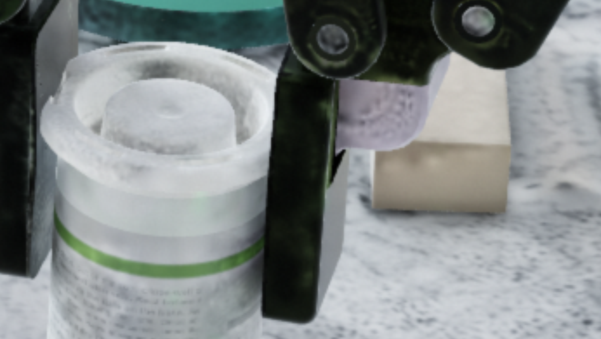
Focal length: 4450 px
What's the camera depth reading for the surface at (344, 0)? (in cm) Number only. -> 55.0
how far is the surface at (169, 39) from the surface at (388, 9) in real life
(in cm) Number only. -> 30.7
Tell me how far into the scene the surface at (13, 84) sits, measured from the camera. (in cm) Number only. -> 56.9
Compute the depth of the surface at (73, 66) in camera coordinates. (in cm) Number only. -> 58.3
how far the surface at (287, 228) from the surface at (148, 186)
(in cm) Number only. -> 2.0
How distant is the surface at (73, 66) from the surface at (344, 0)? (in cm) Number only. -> 4.9
